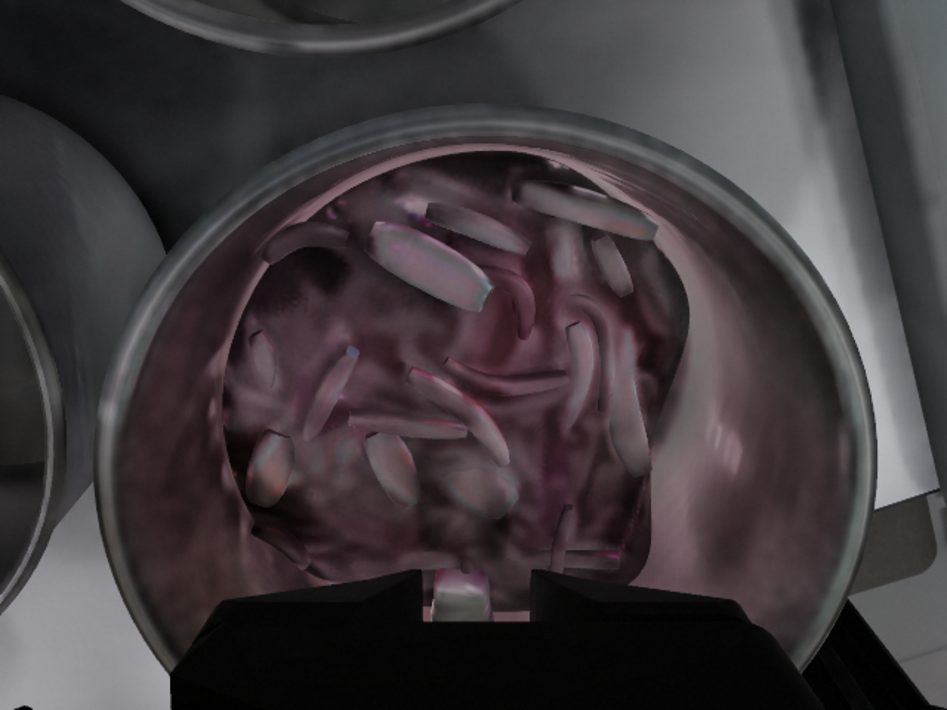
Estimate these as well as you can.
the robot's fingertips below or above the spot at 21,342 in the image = below
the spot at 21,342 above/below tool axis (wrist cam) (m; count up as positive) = +0.046
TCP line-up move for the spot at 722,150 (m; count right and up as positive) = (+0.066, +0.098)
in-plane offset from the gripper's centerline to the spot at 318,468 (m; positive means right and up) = (-0.035, +0.026)
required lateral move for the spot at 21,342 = left
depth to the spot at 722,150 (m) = 0.219
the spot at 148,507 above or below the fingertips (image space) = above
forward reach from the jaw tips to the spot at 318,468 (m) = 0.011
